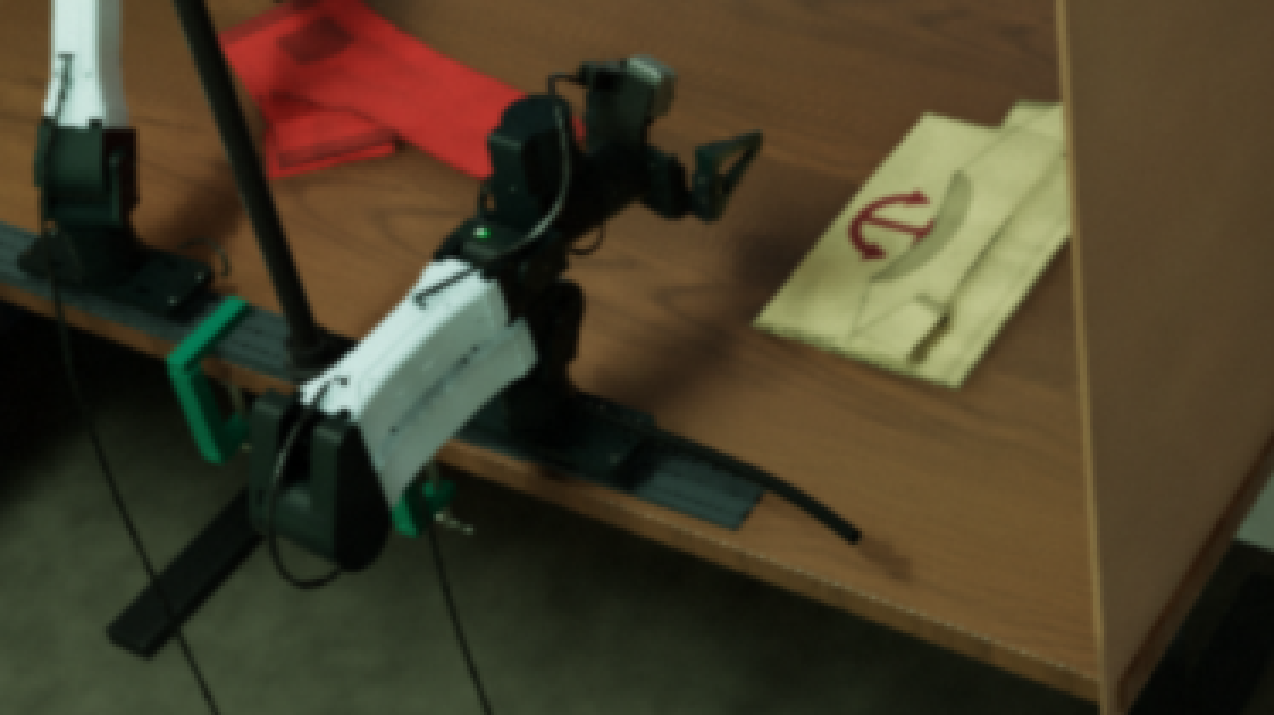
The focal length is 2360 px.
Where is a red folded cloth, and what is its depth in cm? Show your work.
Location: (315, 56)
Endpoints: (241, 80), (497, 80)
Span in the image = 497 - 241 = 256 px
Real span ≈ 28.4 cm
Distance = focal length × real span / span in the image = 2360 × 28.4 / 256 = 261.8 cm
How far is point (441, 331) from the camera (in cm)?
181.9
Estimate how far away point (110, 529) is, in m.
3.13
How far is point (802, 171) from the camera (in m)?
2.26
